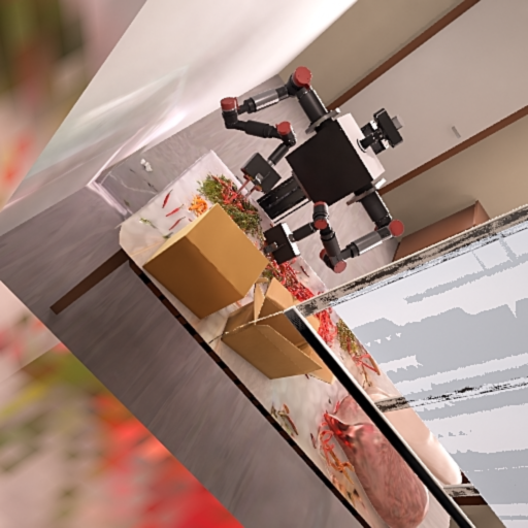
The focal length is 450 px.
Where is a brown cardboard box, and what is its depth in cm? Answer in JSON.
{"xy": [232, 263], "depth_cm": 135.5}
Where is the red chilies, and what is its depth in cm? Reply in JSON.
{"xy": [330, 433], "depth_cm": 172.7}
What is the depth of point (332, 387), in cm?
186.0
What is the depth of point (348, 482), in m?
1.711
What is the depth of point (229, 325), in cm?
155.7
